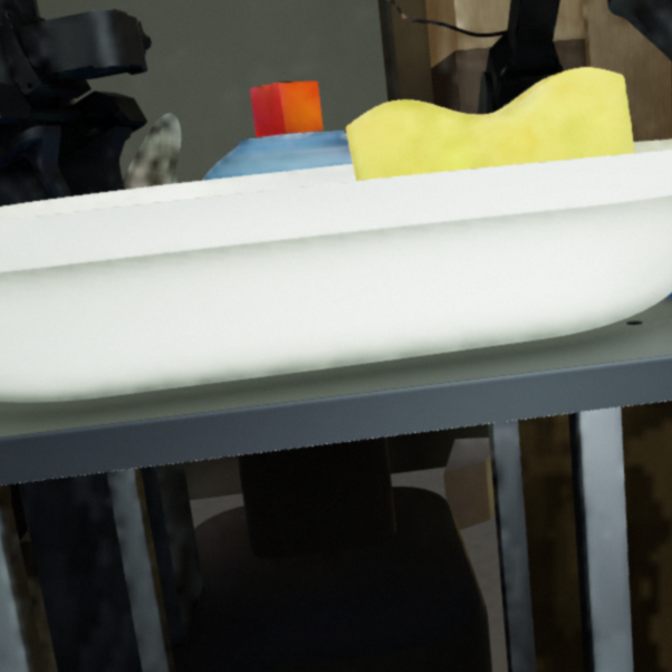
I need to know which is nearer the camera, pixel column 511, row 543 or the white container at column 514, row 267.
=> the white container at column 514, row 267
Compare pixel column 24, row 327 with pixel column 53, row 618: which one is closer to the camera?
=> pixel column 24, row 327
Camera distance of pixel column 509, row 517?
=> 0.635 m
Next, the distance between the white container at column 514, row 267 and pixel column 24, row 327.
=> 0.128 m
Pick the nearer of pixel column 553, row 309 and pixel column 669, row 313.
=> pixel column 553, row 309
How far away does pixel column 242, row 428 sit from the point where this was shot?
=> 0.227 m
